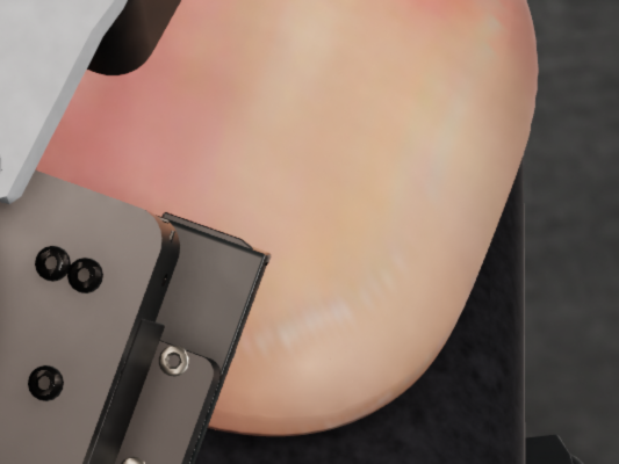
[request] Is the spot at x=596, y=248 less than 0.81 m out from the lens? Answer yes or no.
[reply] No.
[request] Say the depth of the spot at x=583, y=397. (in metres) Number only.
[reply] 1.134
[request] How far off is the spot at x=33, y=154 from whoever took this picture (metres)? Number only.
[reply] 0.458
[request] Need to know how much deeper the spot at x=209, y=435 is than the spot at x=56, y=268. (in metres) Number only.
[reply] 0.119
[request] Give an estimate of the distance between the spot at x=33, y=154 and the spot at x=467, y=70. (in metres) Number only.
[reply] 0.147
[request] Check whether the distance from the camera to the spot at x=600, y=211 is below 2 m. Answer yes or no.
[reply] Yes.
